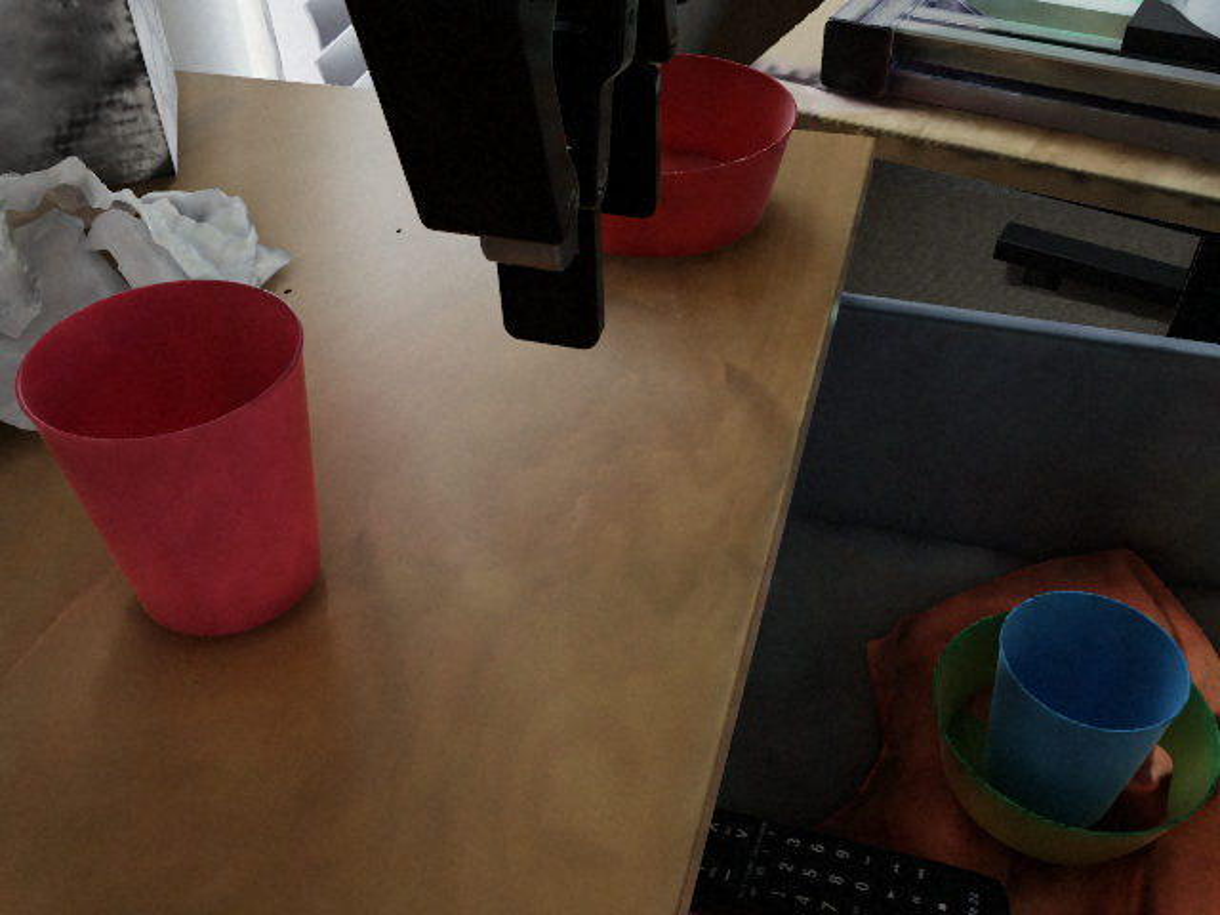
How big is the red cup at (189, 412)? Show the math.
True size ≈ 10.3 cm
Endpoints: (116, 293), (302, 595)
Apparent size = √((302 - 116)² + (595 - 293)²) = 355 px
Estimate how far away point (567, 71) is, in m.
0.22
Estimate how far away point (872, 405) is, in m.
0.66
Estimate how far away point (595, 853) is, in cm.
30.6
